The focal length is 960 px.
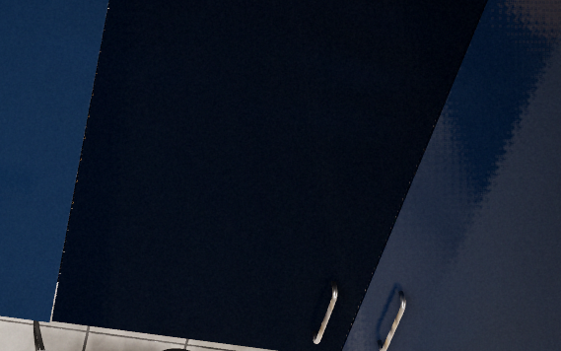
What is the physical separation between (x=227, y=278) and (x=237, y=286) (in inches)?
0.84

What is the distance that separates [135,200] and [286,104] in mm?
248

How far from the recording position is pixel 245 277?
139.9 centimetres

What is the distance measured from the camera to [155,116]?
1.233m

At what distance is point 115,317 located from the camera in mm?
1420

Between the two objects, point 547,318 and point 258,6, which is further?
point 547,318

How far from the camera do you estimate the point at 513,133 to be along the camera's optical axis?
4.263 feet

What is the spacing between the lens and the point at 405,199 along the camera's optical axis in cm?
134.6

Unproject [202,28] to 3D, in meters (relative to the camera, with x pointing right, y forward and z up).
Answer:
(-0.094, 1.169, 0.179)

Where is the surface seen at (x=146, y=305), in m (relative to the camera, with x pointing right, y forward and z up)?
(-0.197, 1.412, -0.190)

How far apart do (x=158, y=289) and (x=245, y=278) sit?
12.7cm

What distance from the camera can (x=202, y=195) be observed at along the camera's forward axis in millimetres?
1310

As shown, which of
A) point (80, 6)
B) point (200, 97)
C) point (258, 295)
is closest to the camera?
point (80, 6)

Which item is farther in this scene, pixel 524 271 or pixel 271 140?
pixel 524 271

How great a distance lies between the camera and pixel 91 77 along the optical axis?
3.913ft

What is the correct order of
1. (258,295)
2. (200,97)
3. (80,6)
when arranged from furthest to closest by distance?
(258,295) > (200,97) > (80,6)

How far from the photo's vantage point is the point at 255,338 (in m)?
1.470

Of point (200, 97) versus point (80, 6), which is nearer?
point (80, 6)

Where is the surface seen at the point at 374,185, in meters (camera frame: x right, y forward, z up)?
(0.129, 1.327, -0.014)

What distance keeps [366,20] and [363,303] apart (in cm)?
46.5

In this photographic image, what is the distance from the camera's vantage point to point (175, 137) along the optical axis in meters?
1.253

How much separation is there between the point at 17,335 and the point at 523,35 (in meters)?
1.194

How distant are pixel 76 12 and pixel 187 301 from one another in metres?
0.478
